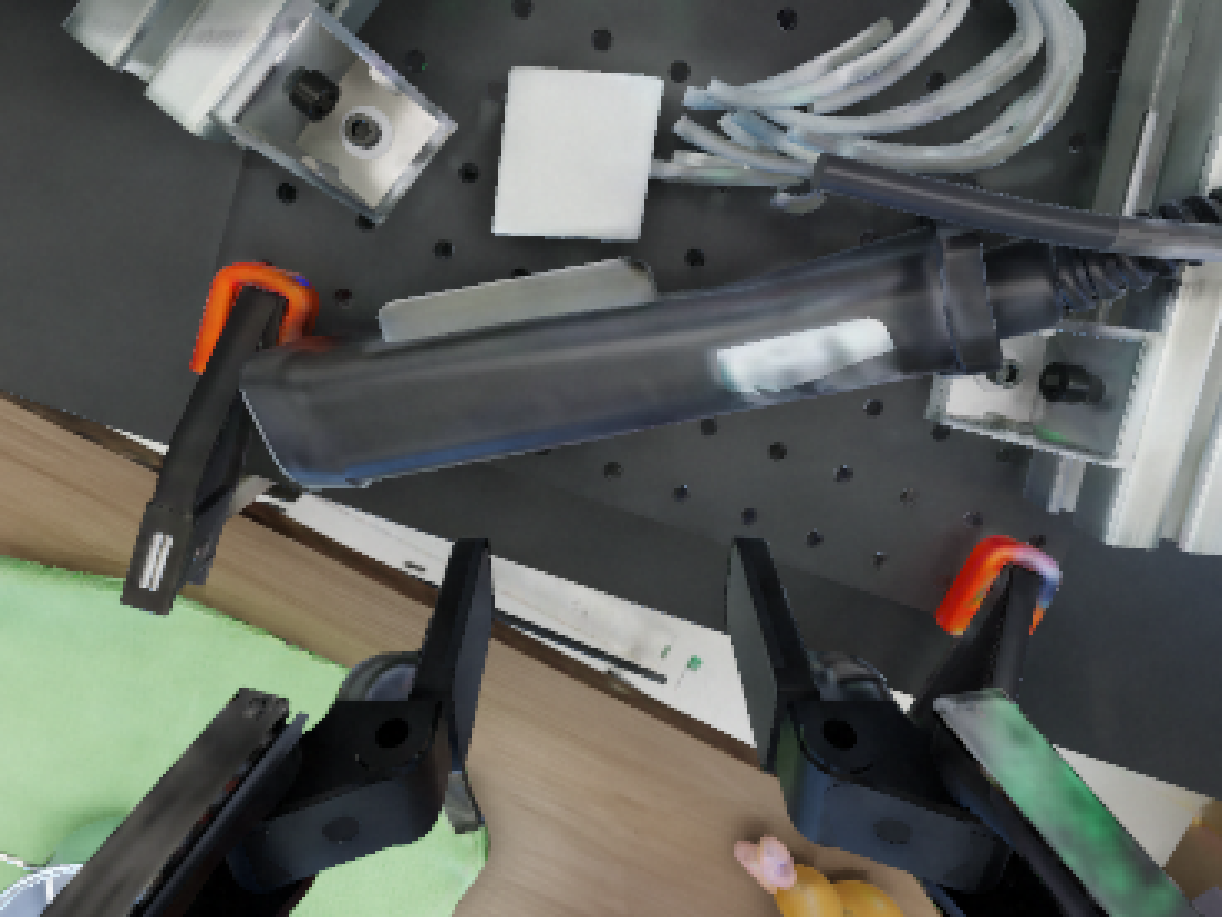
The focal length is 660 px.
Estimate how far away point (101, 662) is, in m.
0.277
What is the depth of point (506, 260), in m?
0.211
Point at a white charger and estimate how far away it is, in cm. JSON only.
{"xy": [569, 117], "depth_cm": 18.2}
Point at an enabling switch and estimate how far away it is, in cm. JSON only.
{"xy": [689, 360], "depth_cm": 16.6}
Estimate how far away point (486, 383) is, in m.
0.164
